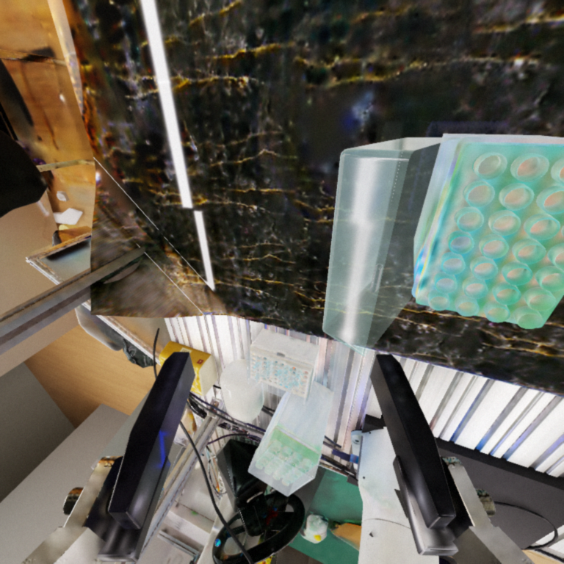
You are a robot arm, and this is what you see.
The tall tip box located at (289, 431) — depth?
441 millimetres.

Does point (162, 467) or the white bag located at (320, 527) sit farther from the camera?
The white bag located at (320, 527).

How far is point (540, 401) from where the picture was taken?
381 millimetres.

Which is nearer in depth, point (219, 33) or the white tip box located at (272, 358)?
Point (219, 33).

Report the depth value at point (255, 75).
299 millimetres.

Estimate depth: point (97, 213).
453 millimetres.

